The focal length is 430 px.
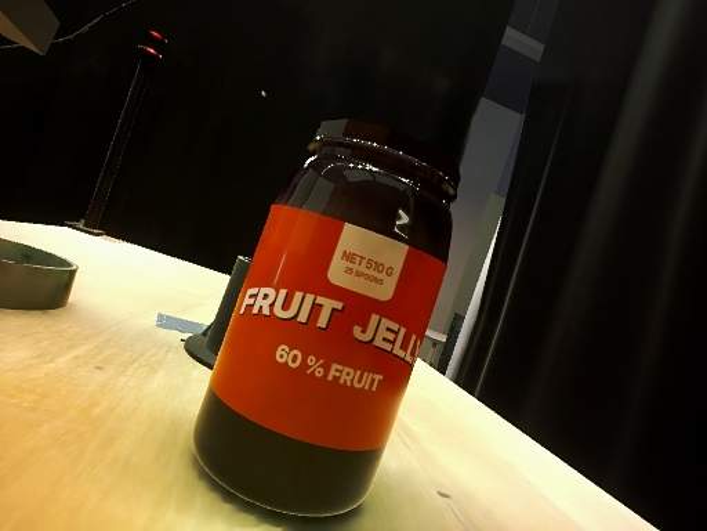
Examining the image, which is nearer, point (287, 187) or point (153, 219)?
point (287, 187)

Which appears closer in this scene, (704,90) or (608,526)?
(608,526)

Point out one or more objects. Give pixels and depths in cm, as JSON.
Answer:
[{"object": "jelly jar", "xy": [304, 369], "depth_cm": 13.2}]

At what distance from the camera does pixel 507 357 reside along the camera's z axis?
0.845m

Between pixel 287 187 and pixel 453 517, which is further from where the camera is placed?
pixel 453 517

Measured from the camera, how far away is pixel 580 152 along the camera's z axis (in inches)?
32.31

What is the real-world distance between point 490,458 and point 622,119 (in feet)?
2.472

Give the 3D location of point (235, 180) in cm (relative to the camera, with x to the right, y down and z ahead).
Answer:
(-25.3, -18.2, 91.6)

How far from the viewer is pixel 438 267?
0.148 m

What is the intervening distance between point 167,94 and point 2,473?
911 millimetres

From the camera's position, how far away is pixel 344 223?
0.134 meters

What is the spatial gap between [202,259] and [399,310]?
840 mm

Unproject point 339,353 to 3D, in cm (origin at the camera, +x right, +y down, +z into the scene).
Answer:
(-0.4, 2.7, 13.2)

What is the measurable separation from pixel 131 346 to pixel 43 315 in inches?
2.13

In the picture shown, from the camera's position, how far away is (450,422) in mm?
323

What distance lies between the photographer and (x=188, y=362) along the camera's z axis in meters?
0.253

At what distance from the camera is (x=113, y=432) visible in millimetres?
151

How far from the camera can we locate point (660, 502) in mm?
461
